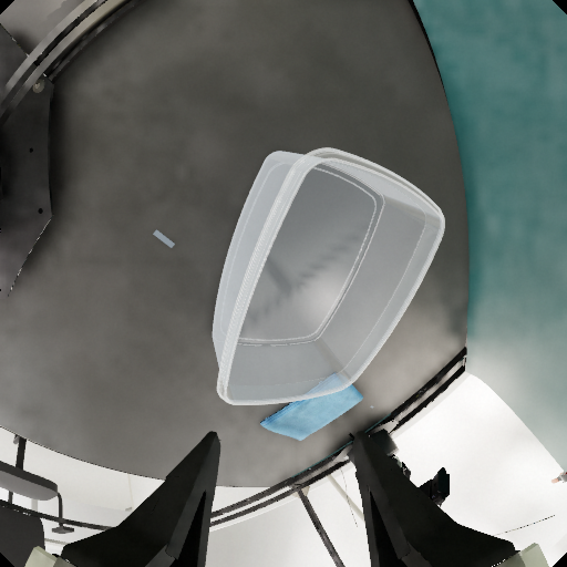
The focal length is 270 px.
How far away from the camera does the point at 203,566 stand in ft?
0.197

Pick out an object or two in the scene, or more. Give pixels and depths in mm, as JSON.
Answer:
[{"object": "clear plastic container", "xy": [309, 264], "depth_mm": 250}]

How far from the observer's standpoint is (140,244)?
0.179 meters

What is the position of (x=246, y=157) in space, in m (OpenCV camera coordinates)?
(-0.026, -0.090, 0.177)

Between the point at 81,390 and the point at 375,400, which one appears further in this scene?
the point at 375,400

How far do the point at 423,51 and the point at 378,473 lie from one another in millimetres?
320

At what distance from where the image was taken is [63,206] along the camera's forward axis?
0.139m

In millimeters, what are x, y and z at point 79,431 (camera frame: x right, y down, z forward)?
(-279, 202, 254)

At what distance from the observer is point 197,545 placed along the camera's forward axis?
0.206 ft

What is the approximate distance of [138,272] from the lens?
19.0 centimetres

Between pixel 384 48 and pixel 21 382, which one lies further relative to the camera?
pixel 21 382

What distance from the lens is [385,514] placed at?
2.43 inches

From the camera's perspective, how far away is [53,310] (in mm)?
171

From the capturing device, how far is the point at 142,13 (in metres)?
0.091

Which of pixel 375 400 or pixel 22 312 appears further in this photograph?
pixel 375 400

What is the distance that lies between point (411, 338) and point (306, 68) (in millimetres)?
427

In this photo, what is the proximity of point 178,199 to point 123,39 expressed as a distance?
0.409ft

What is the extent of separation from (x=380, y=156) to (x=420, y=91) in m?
0.086
